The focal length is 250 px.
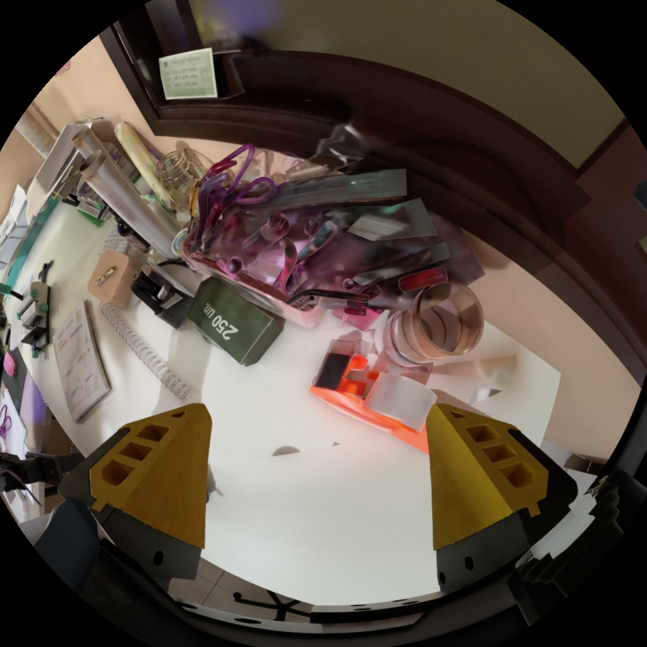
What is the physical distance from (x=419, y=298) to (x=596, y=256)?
24.3 cm

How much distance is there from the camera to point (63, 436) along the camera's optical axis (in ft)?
2.83

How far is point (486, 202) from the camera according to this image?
18.4 cm

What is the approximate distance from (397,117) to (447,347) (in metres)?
0.28

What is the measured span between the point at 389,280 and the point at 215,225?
0.23 meters

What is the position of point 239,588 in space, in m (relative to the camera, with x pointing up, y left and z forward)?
(-1.490, 0.474, 0.793)

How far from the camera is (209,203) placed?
0.27 meters

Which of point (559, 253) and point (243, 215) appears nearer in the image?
point (559, 253)

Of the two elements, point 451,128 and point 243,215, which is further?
point 243,215

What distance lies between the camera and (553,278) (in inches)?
7.71

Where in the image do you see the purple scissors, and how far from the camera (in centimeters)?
(223,196), 26.1 centimeters

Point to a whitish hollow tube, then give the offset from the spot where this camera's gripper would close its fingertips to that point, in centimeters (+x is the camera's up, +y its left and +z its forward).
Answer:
(153, 230), offset (17.3, 24.6, 19.5)

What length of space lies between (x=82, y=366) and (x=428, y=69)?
0.68 metres

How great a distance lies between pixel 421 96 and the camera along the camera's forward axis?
150 millimetres

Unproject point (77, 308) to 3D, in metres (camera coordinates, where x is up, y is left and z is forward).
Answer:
(0.034, 0.534, 0.362)

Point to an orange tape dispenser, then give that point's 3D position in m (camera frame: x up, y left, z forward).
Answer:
(383, 409), at (-0.097, -0.068, 0.270)

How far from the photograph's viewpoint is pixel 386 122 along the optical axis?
0.626 ft

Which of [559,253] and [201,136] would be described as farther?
[201,136]

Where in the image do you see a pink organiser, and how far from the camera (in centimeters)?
(369,279), 24.8 centimeters

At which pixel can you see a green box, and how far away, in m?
(209,308), 0.308 m

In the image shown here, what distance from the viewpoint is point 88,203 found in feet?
1.34

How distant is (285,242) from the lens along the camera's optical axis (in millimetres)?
193

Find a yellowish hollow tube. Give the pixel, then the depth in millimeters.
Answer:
(124,131), 256 millimeters
